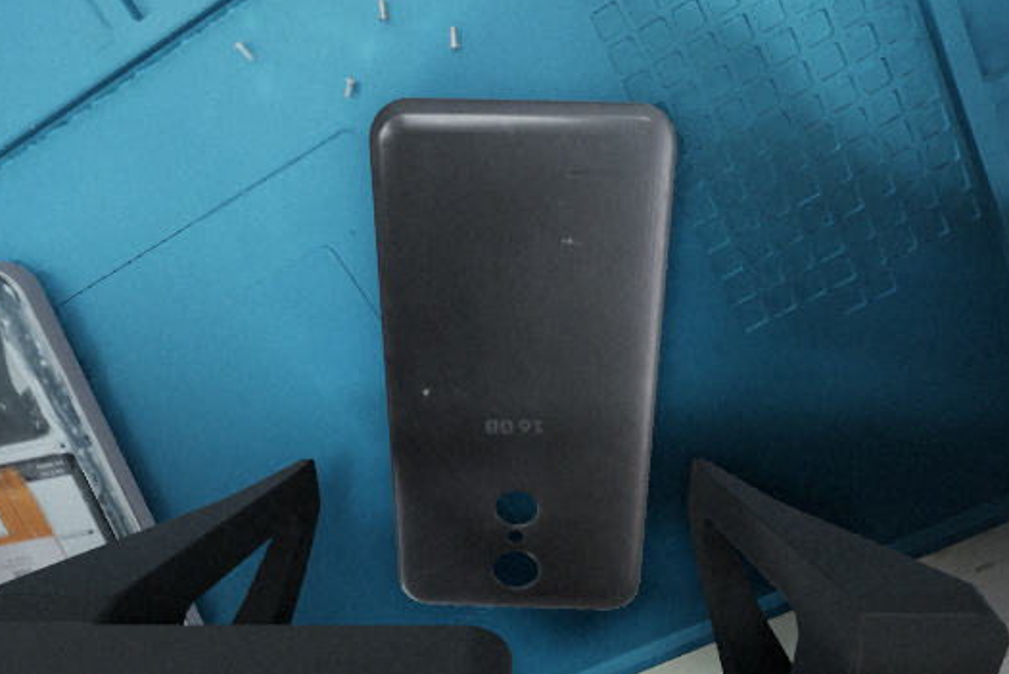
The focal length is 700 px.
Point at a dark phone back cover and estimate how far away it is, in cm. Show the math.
Pixel: (578, 214)
Edge pixels: (383, 348), (659, 357)
Apparent size = √((659 − 383)² + (357 − 348)²) = 276 px
Actual size ≈ 7.0 cm
Distance = focal length × actual size / apparent size = 700 × 7.0 / 276 = 17.8 cm
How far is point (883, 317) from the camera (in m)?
0.180
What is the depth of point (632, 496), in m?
0.193
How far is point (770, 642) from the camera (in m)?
0.140
